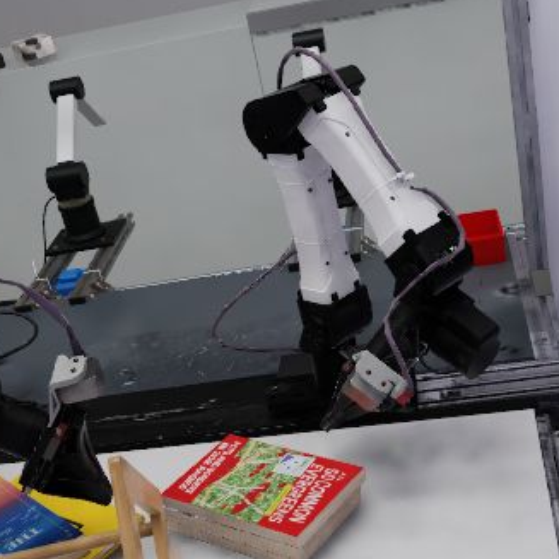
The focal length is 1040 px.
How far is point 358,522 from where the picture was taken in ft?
3.758

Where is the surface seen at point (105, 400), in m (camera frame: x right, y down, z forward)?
(-0.256, 0.178, 1.520)

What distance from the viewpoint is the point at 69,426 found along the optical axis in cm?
104.4

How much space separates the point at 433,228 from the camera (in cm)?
113.3

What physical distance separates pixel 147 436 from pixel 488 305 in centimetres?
54.0

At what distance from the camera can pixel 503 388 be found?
1.342 metres

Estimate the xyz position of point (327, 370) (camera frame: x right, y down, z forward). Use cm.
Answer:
(6.2, 11.7, 134.4)

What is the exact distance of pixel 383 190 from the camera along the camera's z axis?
1.133 meters

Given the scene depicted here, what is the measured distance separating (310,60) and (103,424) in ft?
2.988

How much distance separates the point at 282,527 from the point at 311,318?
1.021 feet

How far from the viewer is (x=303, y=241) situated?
1279 millimetres

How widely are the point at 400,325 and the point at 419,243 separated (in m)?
0.109

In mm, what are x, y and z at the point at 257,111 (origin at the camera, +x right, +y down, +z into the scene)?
(-25, -189, 1206)

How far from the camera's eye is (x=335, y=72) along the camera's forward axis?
117.3 centimetres

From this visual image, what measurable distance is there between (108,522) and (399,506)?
0.337 metres

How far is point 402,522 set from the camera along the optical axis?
1130 mm

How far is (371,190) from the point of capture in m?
1.142
